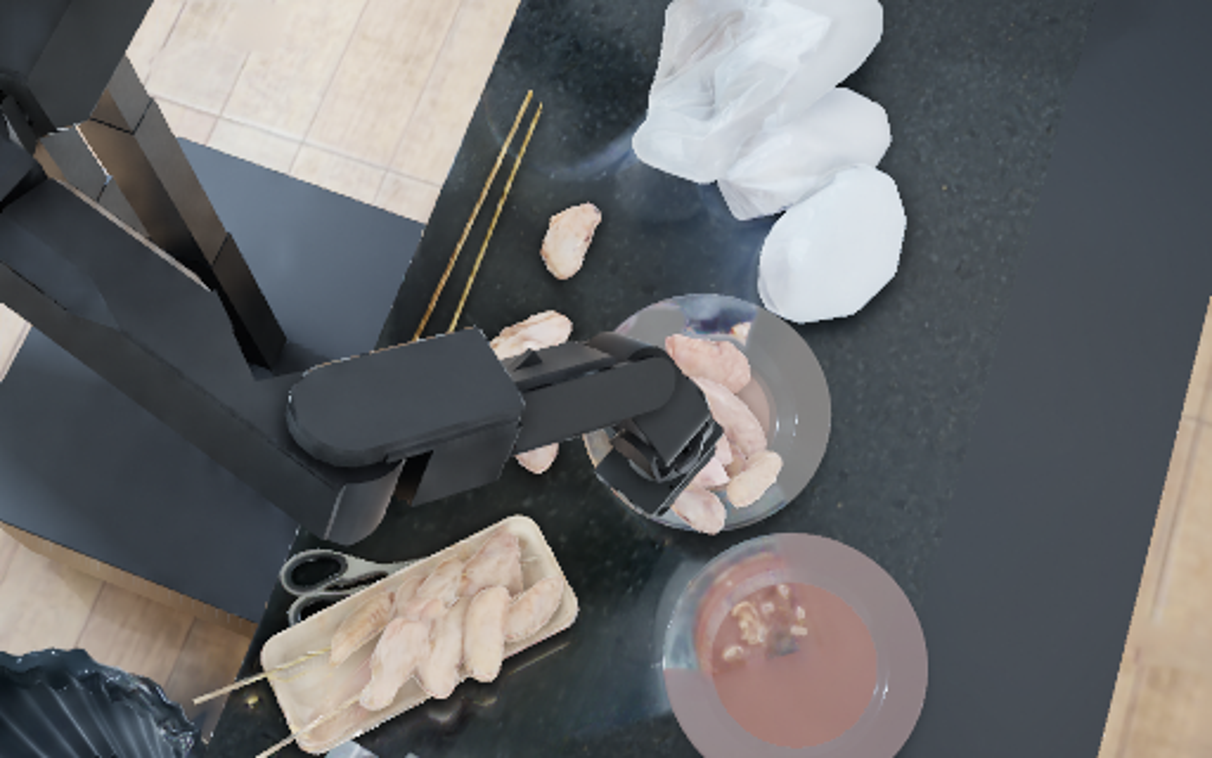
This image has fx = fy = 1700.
Measured side to side, is the small white plastic bag @ 815,273 larger than 0.2 m? -> no
In this picture, how far from the camera is the beige rectangular tray @ 271,654? Tell me briefly. -> About 1.52 m from the camera.
